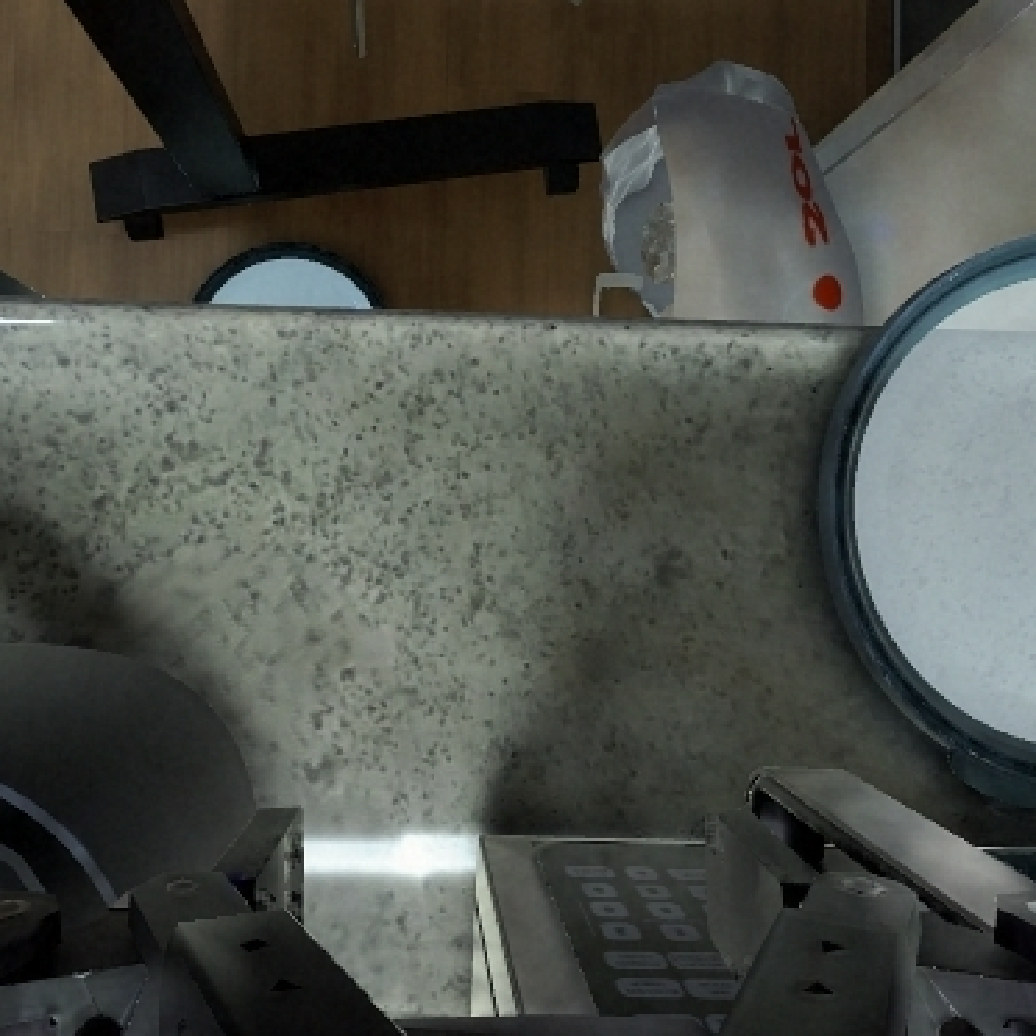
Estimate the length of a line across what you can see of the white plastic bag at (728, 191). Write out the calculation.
True span ~ 27.0 cm
Edges: (599, 187), (829, 195)
Span in the image = sqrt((829 - 599)**2 + (195 - 187)**2) = 230 px
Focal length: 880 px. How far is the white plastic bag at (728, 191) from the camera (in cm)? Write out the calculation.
Depth = focal length * true span / span in the image = 880 * 27.0 / 230 = 103.3 cm
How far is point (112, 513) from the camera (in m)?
0.388
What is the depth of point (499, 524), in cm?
39.8
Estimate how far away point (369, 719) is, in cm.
39.2
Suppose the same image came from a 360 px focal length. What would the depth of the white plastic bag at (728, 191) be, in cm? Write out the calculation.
Depth = focal length * true span / span in the image = 360 * 27.0 / 230 = 42.3 cm
